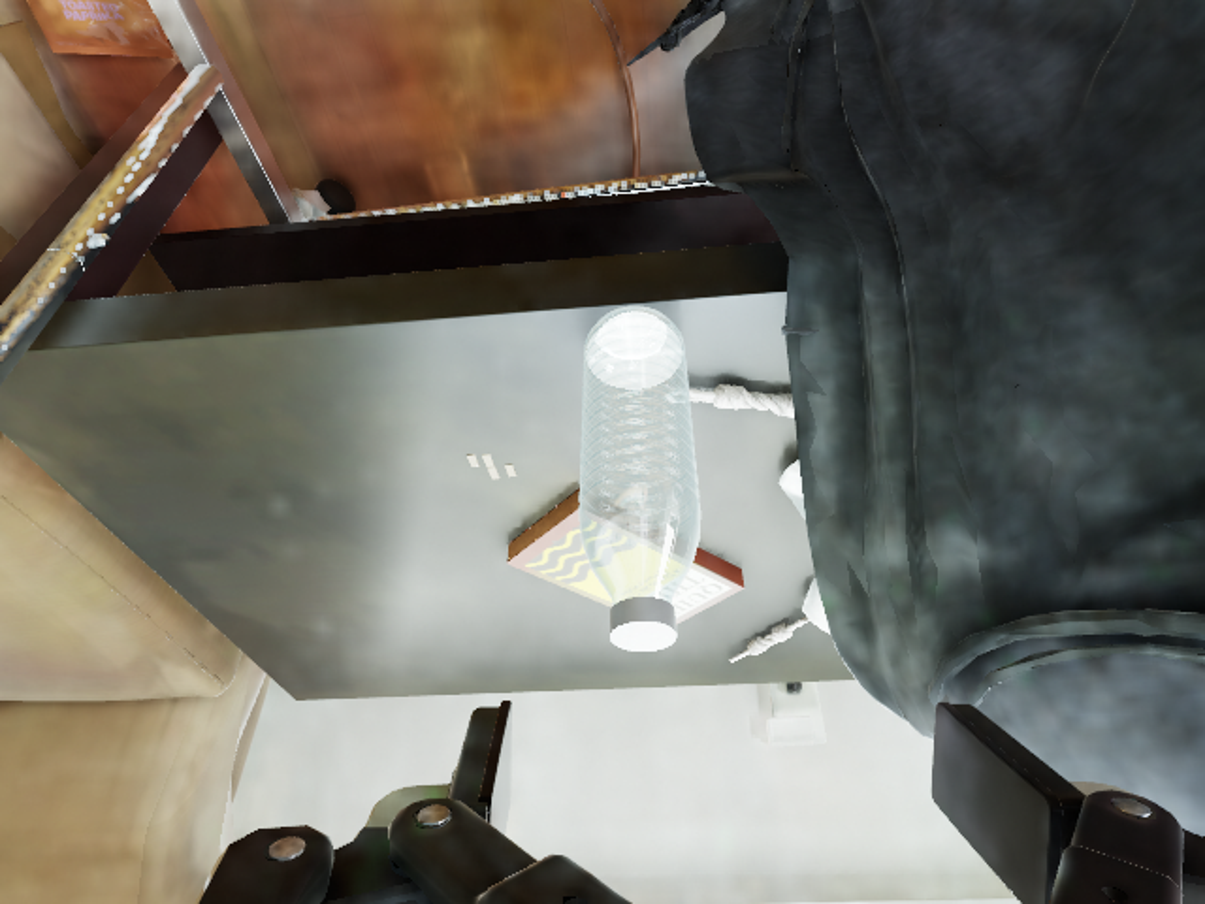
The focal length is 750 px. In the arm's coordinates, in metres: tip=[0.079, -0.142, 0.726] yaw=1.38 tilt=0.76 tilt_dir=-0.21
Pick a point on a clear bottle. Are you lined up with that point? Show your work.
Clear bottle: pixel (616, 484)
Going straight down, the gripper lands: above the image
Gap right in the image ≈ -0.014 m
Gap up in the image ≈ -0.115 m
Image right, in the arm's axes = (cos(yaw), sin(yaw)) = (cos(1.38), sin(1.38)) = (0.190, 0.982)
Image up, in the arm's axes = (-sin(yaw), cos(yaw)) = (-0.982, 0.190)
Move = gap right * image right + gap up * image up = -0.014 * (0.190, 0.982) + (-0.115) * (-0.982, 0.190) = (0.110, -0.036) m
New position = tip + move = (0.079, -0.142) + (0.110, -0.036) = (0.189, -0.178) m
Length of the move = sqrt(0.110^2 + (-0.036)^2) = 0.116 m
Lined up (within 0.02 m)? 0.116 >= 0.02, so no
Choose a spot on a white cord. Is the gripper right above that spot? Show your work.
White cord: pixel (742, 402)
Going straight down, the gripper lands: above the image
Gap right in the image ≈ 0.072 m
Gap up in the image ≈ -0.183 m
Image right, in the arm's axes = (cos(yaw), sin(yaw)) = (cos(1.38), sin(1.38)) = (0.190, 0.982)
Image up, in the arm's axes = (-sin(yaw), cos(yaw)) = (-0.982, 0.190)
Move = gap right * image right + gap up * image up = 0.072 * (0.190, 0.982) + (-0.183) * (-0.982, 0.190) = (0.193, 0.036) m
New position = tip + move = (0.079, -0.142) + (0.193, 0.036) = (0.272, -0.106) m
Length of the move = sqrt(0.193^2 + 0.036^2) = 0.196 m
Lined up (within 0.02 m)? 0.196 >= 0.02, so no
